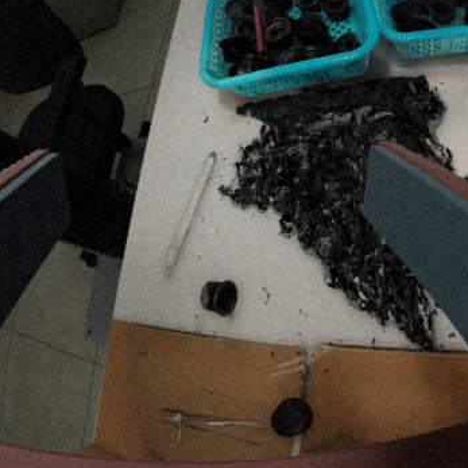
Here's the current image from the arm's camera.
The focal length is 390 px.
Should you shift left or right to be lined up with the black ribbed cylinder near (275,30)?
Right

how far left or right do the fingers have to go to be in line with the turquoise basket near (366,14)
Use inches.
6.7 inches to the right

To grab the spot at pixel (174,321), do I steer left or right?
Left

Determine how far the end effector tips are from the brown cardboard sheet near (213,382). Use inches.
Approx. 13.3 inches

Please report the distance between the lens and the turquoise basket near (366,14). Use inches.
Approx. 13.9 inches

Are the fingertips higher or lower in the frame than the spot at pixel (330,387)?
Higher

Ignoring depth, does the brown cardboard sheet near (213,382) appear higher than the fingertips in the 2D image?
No

